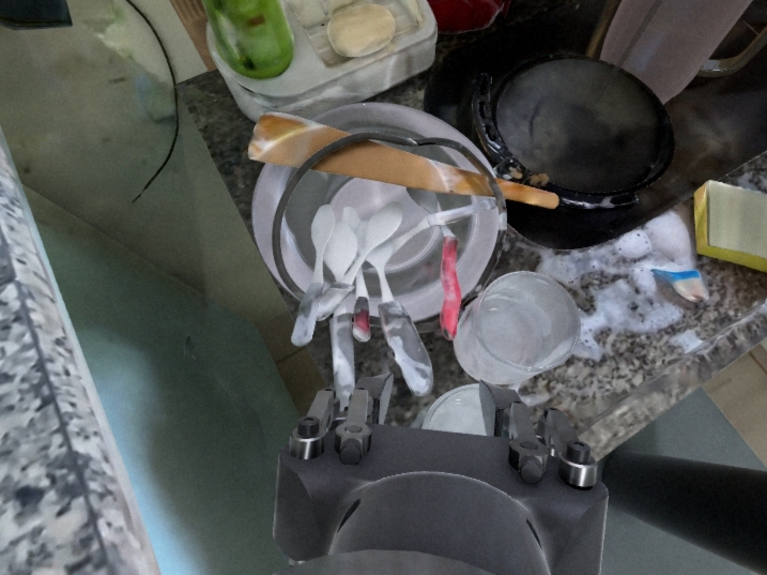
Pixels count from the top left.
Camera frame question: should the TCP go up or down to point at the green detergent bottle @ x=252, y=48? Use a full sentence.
To line up on the green detergent bottle, the camera view shows the gripper should go up.
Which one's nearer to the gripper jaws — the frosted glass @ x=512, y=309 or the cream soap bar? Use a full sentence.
Of the frosted glass @ x=512, y=309 and the cream soap bar, the manipulator's fingertips sit nearer to the frosted glass.
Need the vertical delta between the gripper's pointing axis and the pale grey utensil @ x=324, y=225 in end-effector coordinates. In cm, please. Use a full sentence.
According to the wrist camera, the pale grey utensil @ x=324, y=225 sits relative to the claw's center line at 9.8 cm up.
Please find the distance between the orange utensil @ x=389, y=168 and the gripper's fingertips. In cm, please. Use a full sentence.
The distance separating the orange utensil @ x=389, y=168 from the fingertips is 22.0 cm.
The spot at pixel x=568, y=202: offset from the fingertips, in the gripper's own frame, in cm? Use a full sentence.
The hand-frame displacement from the fingertips to the spot at pixel x=568, y=202 is 14.8 cm to the right, 12.9 cm up and 24.4 cm forward.
